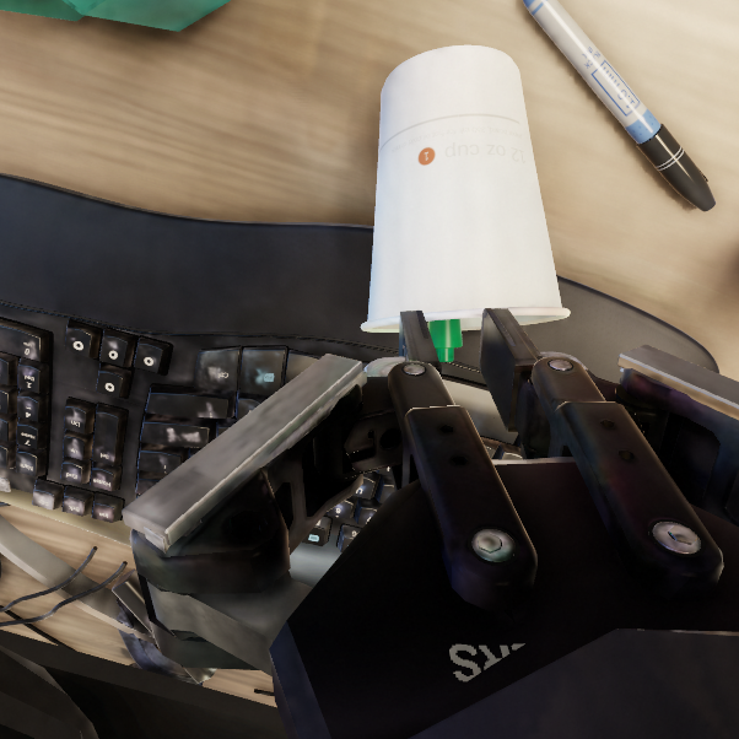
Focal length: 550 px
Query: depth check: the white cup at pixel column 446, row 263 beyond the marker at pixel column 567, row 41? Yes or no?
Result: No.
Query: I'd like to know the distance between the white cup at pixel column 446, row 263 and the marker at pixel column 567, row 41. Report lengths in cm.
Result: About 13 cm.
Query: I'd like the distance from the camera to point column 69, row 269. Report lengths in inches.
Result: About 12 in.
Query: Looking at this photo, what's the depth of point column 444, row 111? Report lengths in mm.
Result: About 213 mm.
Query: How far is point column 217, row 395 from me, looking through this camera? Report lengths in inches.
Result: About 12 in.
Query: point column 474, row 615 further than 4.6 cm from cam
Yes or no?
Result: Yes.
